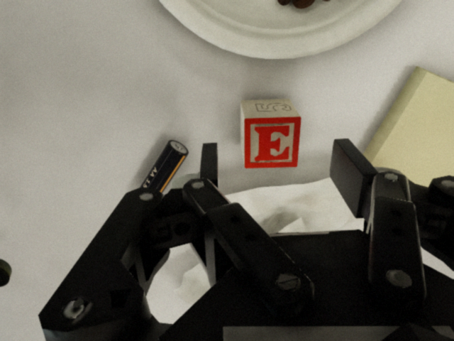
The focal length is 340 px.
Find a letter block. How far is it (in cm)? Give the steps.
Position in the image: (267, 148)
Endpoints: (240, 133), (300, 133)
Span in pixels = 300 - 240 = 60 px
Real span ~ 3.5 cm
Distance = focal length * real span / span in pixels = 340 * 3.5 / 60 = 19.8 cm
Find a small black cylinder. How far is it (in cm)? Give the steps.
Position in the image: (163, 163)
Endpoints: (154, 162), (175, 174)
Span in pixels = sqrt((175 - 154)**2 + (174 - 162)**2) = 24 px
Real span ~ 1.4 cm
Distance = focal length * real span / span in pixels = 340 * 1.4 / 24 = 19.8 cm
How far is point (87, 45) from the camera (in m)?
0.184
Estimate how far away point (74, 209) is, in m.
0.234
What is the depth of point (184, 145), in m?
0.214
